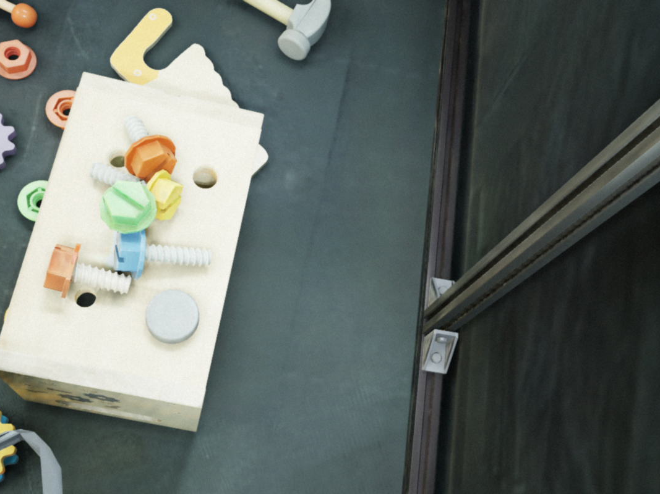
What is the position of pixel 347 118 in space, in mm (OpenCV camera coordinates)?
(15, -112, 734)

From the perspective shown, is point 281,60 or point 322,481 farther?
point 281,60

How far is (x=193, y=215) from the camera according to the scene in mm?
546

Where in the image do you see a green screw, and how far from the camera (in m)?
(138, 204), 0.493 m

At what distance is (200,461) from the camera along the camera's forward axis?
62.0 cm

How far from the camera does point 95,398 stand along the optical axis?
542mm

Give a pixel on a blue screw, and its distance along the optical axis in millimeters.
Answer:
(124, 255), 500 millimeters

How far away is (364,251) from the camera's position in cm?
69.7

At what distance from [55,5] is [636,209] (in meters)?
0.531

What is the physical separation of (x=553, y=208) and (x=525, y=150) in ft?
0.445

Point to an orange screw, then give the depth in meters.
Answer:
[65, 271], 0.491 meters

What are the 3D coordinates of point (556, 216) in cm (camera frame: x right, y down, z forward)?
(11.7, -1.6, 43.2)

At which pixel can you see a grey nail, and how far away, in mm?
[177, 310], 514 mm

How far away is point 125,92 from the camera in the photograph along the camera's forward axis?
565mm

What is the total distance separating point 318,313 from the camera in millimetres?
672

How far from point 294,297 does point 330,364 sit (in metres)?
0.061

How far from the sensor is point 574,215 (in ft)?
1.370

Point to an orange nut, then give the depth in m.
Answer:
(8, 71), 0.685 m

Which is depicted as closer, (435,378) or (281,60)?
(435,378)

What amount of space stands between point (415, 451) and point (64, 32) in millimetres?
451

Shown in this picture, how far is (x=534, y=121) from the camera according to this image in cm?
56.7

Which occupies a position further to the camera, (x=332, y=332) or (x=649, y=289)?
(x=332, y=332)
